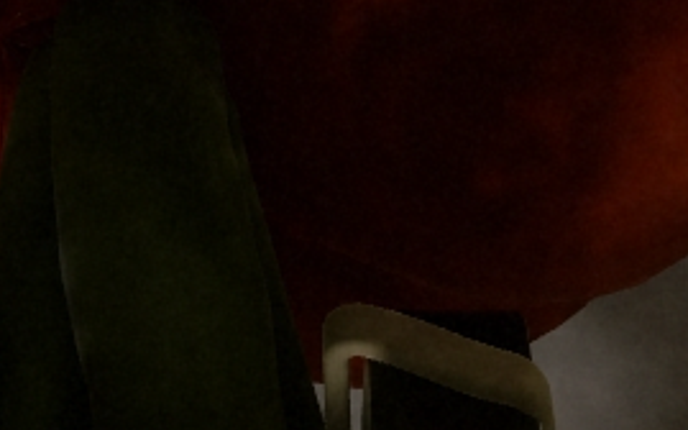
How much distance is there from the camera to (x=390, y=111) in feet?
0.283

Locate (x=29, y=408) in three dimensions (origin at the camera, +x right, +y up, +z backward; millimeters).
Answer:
(-13, -8, -83)

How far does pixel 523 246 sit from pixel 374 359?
0.053ft

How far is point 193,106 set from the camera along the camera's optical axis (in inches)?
3.03

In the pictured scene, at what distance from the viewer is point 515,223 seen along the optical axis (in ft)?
0.301

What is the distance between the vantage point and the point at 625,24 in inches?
3.28

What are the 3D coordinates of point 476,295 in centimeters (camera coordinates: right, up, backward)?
(0.7, -0.4, -10.0)

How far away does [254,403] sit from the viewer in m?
0.076

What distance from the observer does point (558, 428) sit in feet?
0.538

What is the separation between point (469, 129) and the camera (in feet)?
0.286

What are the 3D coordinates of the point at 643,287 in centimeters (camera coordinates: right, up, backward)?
(2.5, -0.6, -16.3)

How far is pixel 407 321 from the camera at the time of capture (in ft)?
0.262

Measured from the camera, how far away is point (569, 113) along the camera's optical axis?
8.6 centimetres
